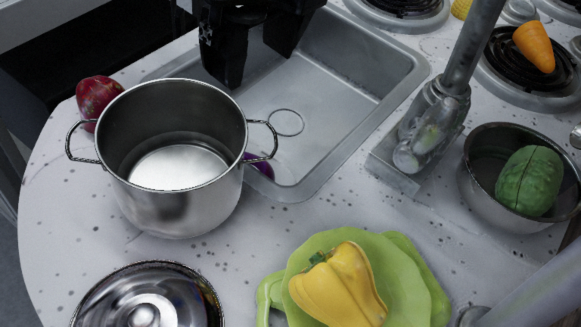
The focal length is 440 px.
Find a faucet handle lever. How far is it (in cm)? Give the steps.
Position in the image: (422, 145)
Opposite edges: (416, 125), (438, 144)
Size in the image = sqrt((438 - 416)**2 + (144 - 125)**2) = 29 px
True size ~ 2.0 cm
Distance from the camera = focal length * true size / size in the image = 440 * 2.0 / 29 = 30.3 cm
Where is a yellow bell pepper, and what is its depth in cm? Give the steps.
Position in the image: (332, 303)
Opposite edges: (302, 309), (369, 280)
Size in the image = sqrt((369 - 302)**2 + (309 - 280)**2) = 73 px
True size ~ 4.1 cm
Distance from the camera = focal length * true size / size in the image = 440 * 4.1 / 73 = 24.7 cm
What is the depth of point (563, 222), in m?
0.36
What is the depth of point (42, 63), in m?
0.56
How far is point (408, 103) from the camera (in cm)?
42.4
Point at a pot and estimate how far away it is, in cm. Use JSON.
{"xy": [143, 144], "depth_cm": 33.8}
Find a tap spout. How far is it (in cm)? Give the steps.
Position in the image: (466, 45)
Opposite edges: (457, 37), (484, 49)
Size in the image = sqrt((484 - 457)**2 + (49 - 37)**2) = 30 px
True size ~ 1.9 cm
Distance from the camera = focal length * true size / size in the image = 440 * 1.9 / 30 = 27.9 cm
